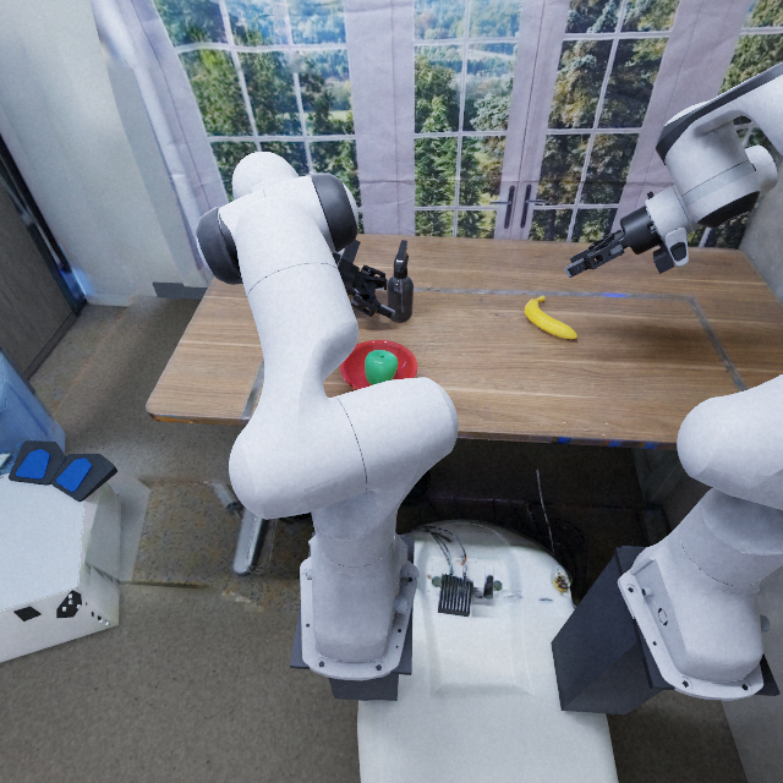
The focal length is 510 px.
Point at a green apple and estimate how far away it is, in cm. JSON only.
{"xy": [381, 360], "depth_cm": 103.0}
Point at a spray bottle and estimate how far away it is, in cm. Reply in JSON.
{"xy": [401, 294], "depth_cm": 116.6}
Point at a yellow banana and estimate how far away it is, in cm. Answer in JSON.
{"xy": [541, 316], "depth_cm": 120.8}
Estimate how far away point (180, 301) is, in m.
2.689
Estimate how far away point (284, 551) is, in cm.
174.1
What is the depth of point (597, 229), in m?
1.480
